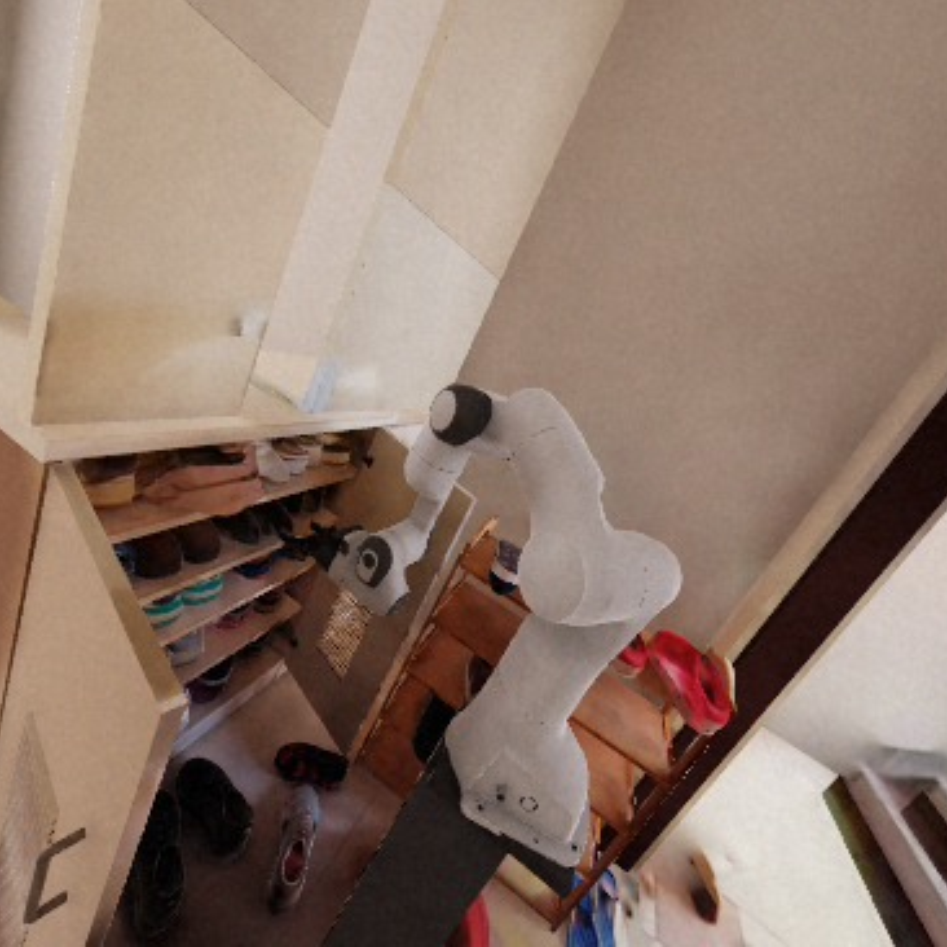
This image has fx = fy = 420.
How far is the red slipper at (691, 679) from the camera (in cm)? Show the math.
Actual size ≈ 11.2 cm
Opposite edges: (670, 691), (713, 667)
Apparent size = √((713 − 670)² + (691 − 667)²) = 49 px
Depth = focal length × actual size / apparent size = 420 × 11.2 / 49 = 96.0 cm
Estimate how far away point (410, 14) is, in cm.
140.9
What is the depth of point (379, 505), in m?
1.141
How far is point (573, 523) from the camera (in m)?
0.475
